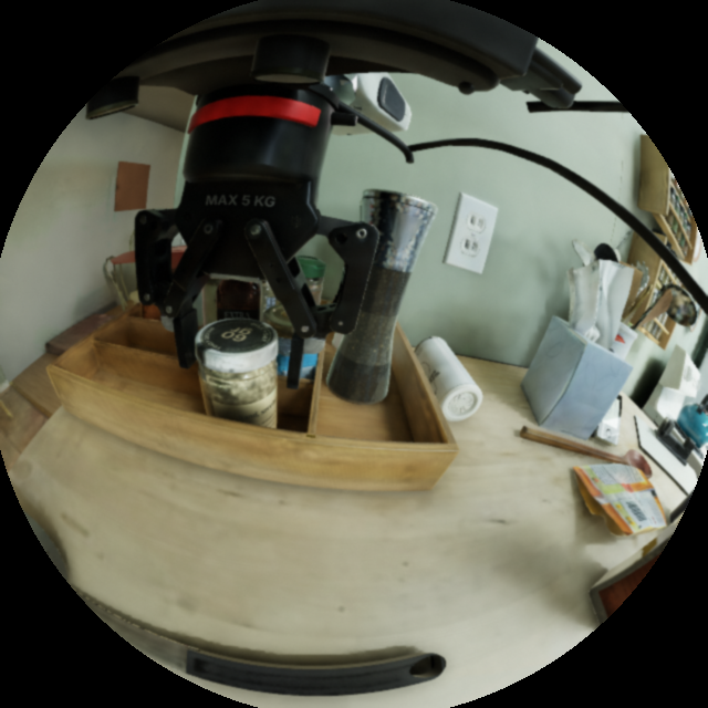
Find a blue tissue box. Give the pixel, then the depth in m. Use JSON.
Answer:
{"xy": [582, 374], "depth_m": 0.221}

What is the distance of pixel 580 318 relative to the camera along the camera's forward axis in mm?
236

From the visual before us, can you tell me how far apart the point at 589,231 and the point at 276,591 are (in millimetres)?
657

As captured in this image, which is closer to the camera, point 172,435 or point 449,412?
point 172,435

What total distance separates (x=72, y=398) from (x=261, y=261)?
0.22m

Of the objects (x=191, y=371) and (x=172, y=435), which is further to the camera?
(x=191, y=371)

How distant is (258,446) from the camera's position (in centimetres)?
13.8

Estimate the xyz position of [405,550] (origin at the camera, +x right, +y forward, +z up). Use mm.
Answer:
(34, 129, -129)

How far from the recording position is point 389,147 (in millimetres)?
261

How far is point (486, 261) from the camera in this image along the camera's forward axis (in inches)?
13.43

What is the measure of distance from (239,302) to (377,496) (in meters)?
0.18

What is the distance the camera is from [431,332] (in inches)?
15.78

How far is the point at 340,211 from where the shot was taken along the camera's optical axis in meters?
0.31

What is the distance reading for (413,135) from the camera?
25.0 cm

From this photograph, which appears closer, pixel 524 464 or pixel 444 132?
pixel 524 464

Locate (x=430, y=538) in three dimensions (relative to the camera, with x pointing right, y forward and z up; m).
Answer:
(0.054, 0.138, -0.128)

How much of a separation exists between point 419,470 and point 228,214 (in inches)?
7.57

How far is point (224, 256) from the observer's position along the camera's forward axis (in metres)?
0.11
